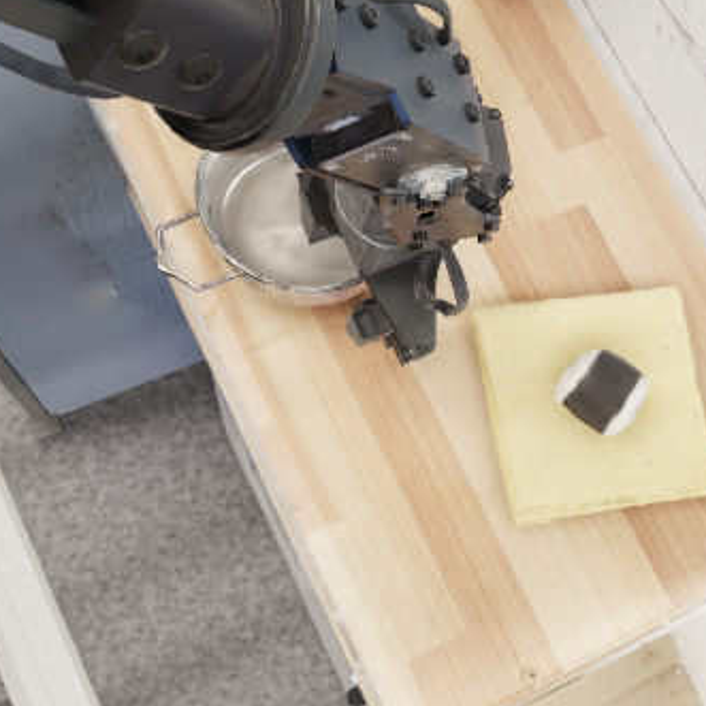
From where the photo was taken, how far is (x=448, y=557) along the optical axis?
0.420 metres

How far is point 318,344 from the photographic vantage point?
17.88 inches

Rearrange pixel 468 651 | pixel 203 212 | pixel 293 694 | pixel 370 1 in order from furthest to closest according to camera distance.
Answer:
pixel 293 694
pixel 203 212
pixel 468 651
pixel 370 1

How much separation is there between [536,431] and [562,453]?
1.5 cm

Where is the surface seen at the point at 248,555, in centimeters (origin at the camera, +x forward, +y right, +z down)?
(100.9, -10.9, 21.3)

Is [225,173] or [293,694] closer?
[225,173]

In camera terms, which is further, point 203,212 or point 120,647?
point 120,647

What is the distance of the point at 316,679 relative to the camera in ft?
3.165

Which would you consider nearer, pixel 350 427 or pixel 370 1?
pixel 370 1

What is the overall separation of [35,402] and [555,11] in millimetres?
663

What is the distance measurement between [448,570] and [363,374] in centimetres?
9.9

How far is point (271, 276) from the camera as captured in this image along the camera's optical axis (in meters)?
0.463

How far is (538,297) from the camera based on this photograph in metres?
0.470

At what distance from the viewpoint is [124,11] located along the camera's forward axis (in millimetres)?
176

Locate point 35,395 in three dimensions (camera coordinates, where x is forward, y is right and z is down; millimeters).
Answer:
(981, -307, 45)

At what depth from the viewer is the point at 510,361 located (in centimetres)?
44.6

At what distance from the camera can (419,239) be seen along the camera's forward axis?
0.995 feet

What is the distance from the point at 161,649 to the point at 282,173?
640 millimetres

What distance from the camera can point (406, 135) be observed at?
0.779 ft

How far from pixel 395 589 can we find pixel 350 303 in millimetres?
137

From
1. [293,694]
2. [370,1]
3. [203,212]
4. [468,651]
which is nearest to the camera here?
[370,1]

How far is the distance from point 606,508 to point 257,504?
0.645 meters

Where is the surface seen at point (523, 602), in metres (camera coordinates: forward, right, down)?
(0.414, 0.076, 0.111)
